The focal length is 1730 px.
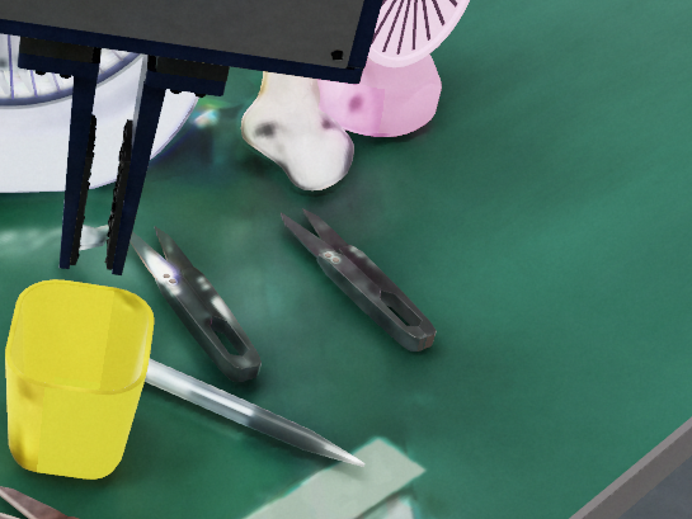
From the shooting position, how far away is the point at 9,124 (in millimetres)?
797

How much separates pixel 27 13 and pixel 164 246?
0.854 feet

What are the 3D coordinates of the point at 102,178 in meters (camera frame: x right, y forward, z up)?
(-0.116, 0.823, 0.039)

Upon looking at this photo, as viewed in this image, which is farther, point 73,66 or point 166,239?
point 166,239

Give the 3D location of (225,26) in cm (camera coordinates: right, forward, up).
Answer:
(-3.8, 55.1, 7.4)

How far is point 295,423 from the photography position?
2.341ft

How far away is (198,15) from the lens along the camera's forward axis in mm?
548

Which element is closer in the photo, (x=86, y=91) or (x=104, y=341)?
(x=86, y=91)

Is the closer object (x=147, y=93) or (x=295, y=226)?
(x=147, y=93)

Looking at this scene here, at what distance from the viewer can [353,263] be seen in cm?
80.3

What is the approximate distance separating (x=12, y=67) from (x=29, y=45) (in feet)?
0.69

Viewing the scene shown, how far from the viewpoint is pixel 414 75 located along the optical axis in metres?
0.90

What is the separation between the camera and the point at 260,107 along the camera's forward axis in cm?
87.4

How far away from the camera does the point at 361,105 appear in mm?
890

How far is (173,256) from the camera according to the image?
0.79 m

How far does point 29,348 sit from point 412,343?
0.573 feet

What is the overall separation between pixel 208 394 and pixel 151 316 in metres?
0.06

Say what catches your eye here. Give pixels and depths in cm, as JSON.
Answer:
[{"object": "yellow tub", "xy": [100, 349], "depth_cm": 70.1}]
